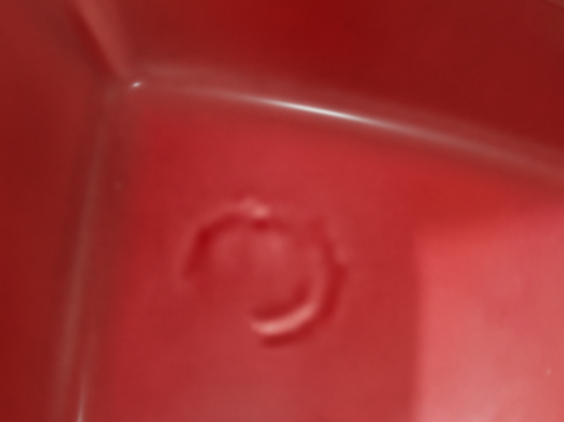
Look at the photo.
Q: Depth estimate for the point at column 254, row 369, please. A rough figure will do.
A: The camera is 9 cm from the point at column 254, row 369.
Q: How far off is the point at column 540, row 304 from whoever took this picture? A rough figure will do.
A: The camera is 10 cm from the point at column 540, row 304.
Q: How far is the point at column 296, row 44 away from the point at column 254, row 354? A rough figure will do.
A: 5 cm
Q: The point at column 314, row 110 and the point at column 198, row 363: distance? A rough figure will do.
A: Somewhere around 5 cm.
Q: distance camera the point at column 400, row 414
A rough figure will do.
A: The depth is 9 cm.
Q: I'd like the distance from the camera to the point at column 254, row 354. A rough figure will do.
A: 9 cm, roughly.
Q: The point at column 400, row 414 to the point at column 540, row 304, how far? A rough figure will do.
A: Roughly 4 cm in a straight line.
